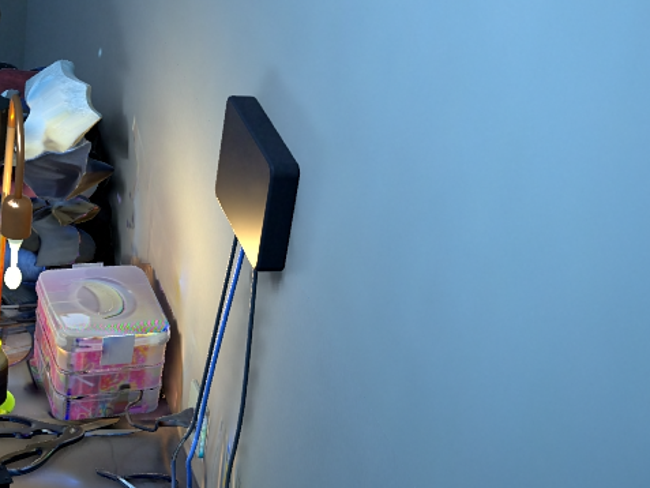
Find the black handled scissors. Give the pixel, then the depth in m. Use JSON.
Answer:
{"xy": [71, 432], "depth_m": 1.962}

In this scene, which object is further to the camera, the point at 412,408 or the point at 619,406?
the point at 412,408

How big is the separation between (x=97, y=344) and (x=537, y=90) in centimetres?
103.6

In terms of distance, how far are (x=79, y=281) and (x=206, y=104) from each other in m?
0.361

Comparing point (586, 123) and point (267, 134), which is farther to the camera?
point (267, 134)

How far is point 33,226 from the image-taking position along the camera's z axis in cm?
215.3

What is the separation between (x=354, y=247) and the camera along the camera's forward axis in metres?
1.384

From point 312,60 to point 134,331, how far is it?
622 millimetres

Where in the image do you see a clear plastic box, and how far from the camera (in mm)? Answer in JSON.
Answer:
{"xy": [116, 379], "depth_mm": 1993}

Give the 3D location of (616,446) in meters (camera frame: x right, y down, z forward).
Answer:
(0.188, 0.131, 0.960)

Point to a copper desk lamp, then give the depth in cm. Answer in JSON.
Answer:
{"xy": [18, 222], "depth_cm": 183.2}

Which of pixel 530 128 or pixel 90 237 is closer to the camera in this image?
pixel 530 128

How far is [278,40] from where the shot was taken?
62.00 inches

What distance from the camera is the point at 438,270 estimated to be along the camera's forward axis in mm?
1211

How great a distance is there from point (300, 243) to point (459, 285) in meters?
0.379

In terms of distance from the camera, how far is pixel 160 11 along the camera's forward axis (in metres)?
2.050

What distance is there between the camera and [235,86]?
1.728 m

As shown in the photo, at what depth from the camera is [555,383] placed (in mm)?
1034

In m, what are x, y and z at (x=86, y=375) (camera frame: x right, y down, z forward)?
(-0.318, 0.175, 1.971)

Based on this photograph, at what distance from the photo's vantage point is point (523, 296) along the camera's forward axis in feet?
3.523
